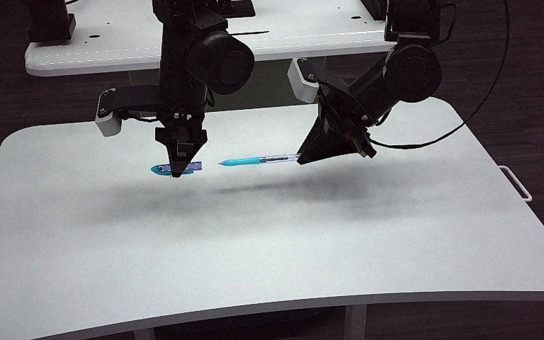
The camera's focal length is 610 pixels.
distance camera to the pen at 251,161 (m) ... 0.80
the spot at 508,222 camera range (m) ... 0.76
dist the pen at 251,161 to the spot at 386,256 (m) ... 0.22
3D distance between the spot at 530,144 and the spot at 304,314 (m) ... 1.18
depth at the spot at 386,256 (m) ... 0.71
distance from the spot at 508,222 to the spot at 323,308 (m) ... 0.75
